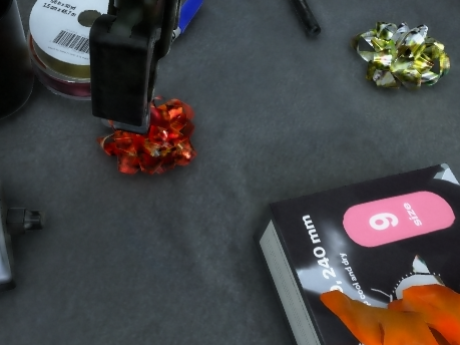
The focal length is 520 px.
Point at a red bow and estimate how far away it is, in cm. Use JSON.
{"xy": [170, 140], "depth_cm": 39.1}
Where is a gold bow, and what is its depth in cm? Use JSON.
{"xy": [400, 49], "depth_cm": 46.9}
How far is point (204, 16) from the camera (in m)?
0.502
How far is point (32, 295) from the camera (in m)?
0.355
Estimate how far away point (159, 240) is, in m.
0.379
